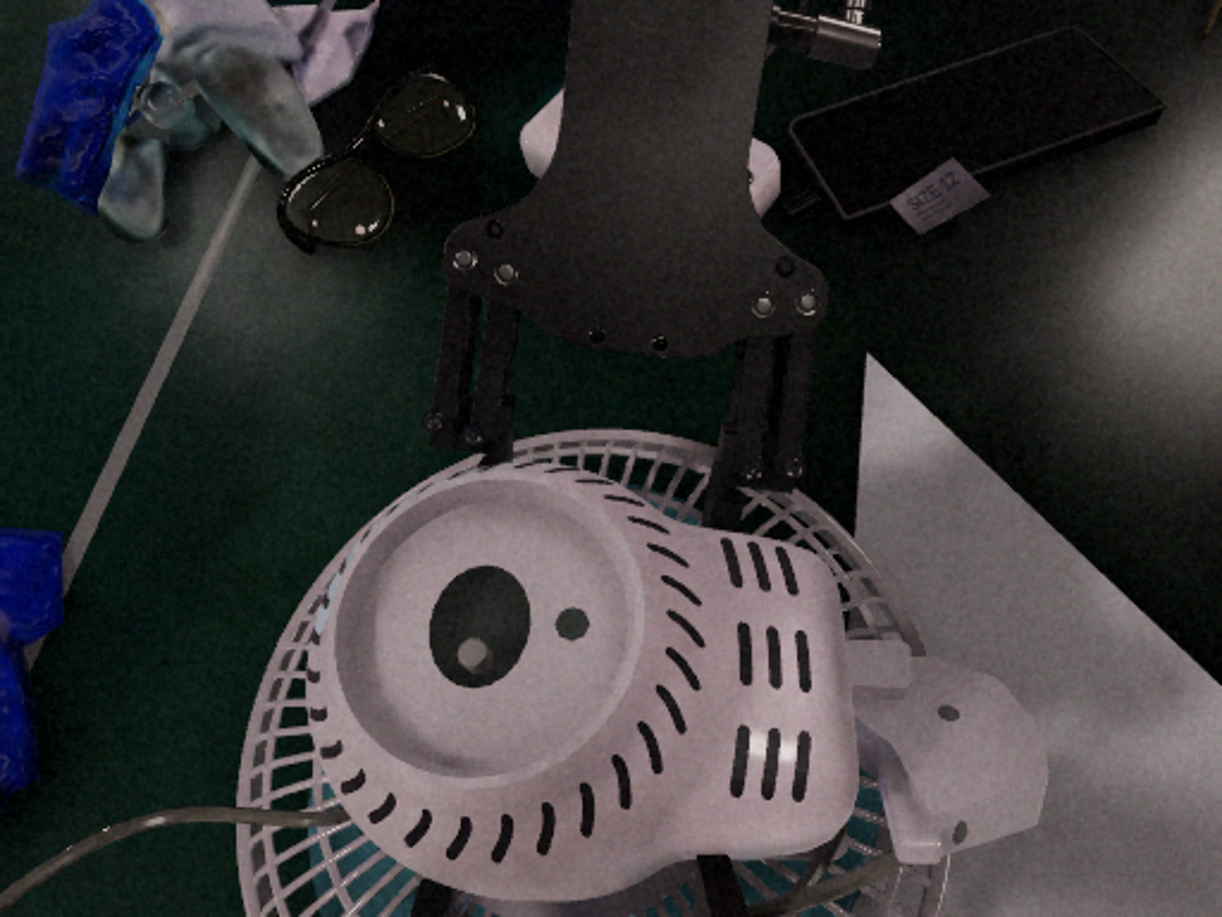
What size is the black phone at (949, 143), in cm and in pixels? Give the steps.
Physical size ≈ 16.4 cm
Endpoints: (816, 189), (1138, 79)
Size in pixels = √((1138 − 816)² + (189 − 79)²) = 340 px
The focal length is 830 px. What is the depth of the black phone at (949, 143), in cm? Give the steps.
Distance from the camera = focal length × physical size ÷ size in pixels = 830 × 16.4 ÷ 340 = 40.0 cm
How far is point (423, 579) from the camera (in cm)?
15.6
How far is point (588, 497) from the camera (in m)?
0.154
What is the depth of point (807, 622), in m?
0.171
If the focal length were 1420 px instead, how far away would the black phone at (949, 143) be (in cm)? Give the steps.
Distance from the camera = focal length × physical size ÷ size in pixels = 1420 × 16.4 ÷ 340 = 68.5 cm
